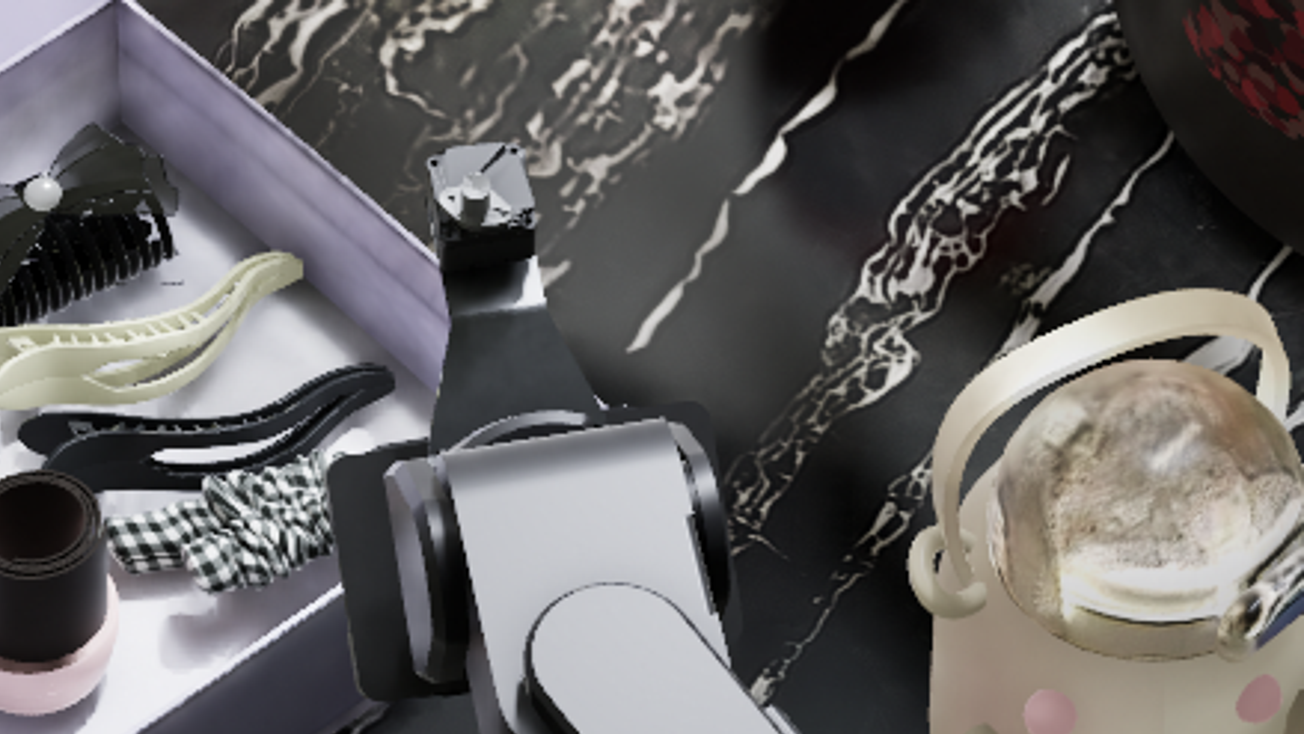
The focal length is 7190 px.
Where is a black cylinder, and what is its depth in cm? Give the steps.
Location: (54, 557)
Opposite edges: (32, 469), (41, 662)
Size in pixels = √((41 - 32)² + (662 - 469)²) = 193 px
Physical size ≈ 5.5 cm
Depth = focal length × physical size / size in pixels = 7190 × 5.5 / 193 = 204.9 cm
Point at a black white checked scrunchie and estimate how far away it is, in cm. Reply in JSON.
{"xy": [283, 527], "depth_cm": 209.0}
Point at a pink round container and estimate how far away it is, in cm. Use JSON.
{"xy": [28, 679], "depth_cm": 206.3}
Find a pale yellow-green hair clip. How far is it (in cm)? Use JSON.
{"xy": [25, 358], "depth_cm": 213.5}
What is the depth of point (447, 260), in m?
1.87
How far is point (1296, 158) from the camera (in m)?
2.15
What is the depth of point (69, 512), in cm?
206.2
